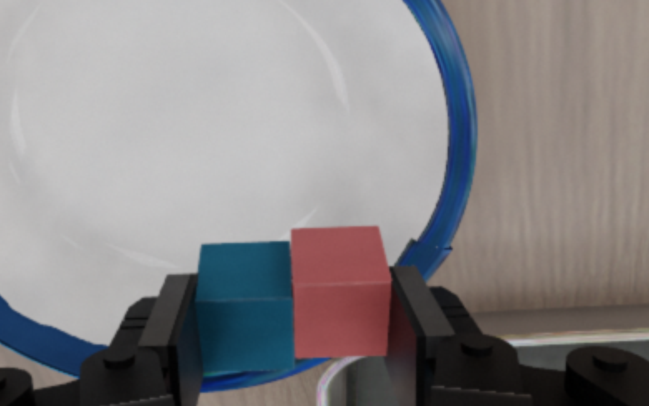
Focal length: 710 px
Q: Where along the depth axis is the blue block near (232, 321), counting from the camera?
A: 24.3 cm B: 8.6 cm C: 40.8 cm D: 14.5 cm
A: D: 14.5 cm
Q: Estimate how far the red block near (335, 273) lies from the blue block near (232, 321) in the physical scene. (Unit: cm)
A: 2.3 cm
Q: How far does the camera sit from the grey tray near (628, 315)?
A: 24.4 cm B: 16.7 cm
A: A: 24.4 cm
Q: For my depth test, please say which of the red block near (335, 273) and the point at (451, 193) is the farther object.
A: the red block near (335, 273) B: the point at (451, 193)
A: B: the point at (451, 193)
Q: How much more depth does the point at (70, 2) have than the point at (195, 318)?
A: 9.0 cm B: 6.2 cm C: 4.2 cm D: 2.9 cm
A: D: 2.9 cm
Q: Give me the depth of the point at (280, 197).
A: 13.1 cm B: 20.7 cm C: 32.8 cm
A: B: 20.7 cm
